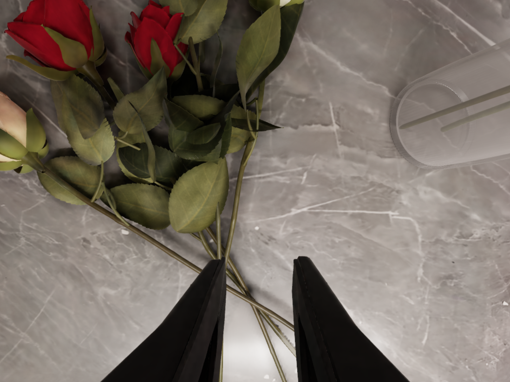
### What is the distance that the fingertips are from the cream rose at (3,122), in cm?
22.0 cm

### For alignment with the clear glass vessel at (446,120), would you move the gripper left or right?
right

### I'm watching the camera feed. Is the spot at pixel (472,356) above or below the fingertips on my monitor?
below

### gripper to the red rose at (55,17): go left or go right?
left

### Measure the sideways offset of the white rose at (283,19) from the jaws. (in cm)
right: 1.5 cm

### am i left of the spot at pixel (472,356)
yes

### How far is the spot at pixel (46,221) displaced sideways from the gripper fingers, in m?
left: 0.172 m

